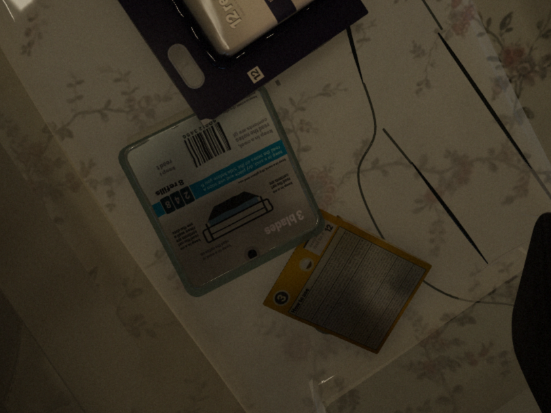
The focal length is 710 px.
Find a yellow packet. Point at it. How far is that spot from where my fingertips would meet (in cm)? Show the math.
Where the fingertips would meet: at (251, 233), depth ~ 9.7 cm
Yellow packet: at (364, 304), depth ~ 51.5 cm
Ahead = object depth - fingertip depth = 51.5 - 9.7 = 41.8 cm
Right of the fingertips ~ 8.4 cm
Down from the fingertips ~ 10.3 cm
Distance = sqrt(ahead**2 + right**2 + down**2) = sqrt(41.8**2 + 8.4**2 + 10.3**2) = 43.9 cm
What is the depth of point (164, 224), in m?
0.450
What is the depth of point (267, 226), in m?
0.466
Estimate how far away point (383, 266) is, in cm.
51.2
